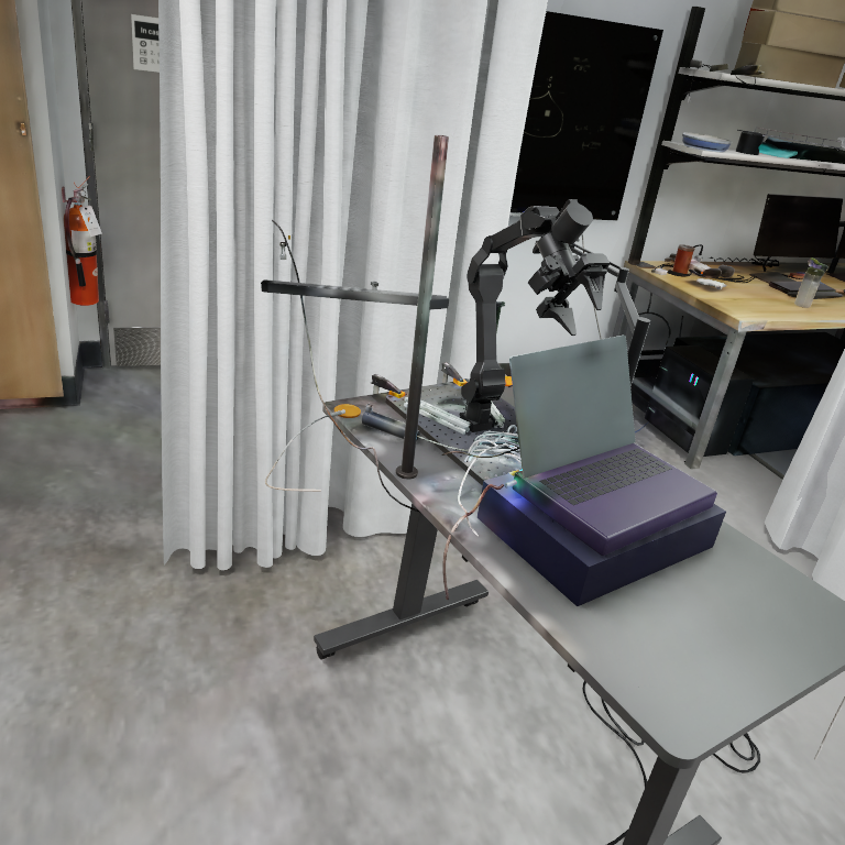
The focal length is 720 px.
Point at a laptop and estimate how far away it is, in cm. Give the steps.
Pixel: (573, 421)
Edges: (531, 353), (640, 539)
Size in pixels = √((640 − 531)² + (539 − 353)²) = 216 px
True size ≈ 40.5 cm
Distance from the camera = focal length × true size ÷ size in pixels = 720 × 40.5 ÷ 216 = 135.0 cm
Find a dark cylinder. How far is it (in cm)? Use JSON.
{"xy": [396, 427], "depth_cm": 175.2}
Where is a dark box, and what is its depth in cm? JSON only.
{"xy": [556, 545], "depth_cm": 131.6}
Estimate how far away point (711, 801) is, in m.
1.970
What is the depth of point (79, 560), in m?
2.461
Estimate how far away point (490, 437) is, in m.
1.797
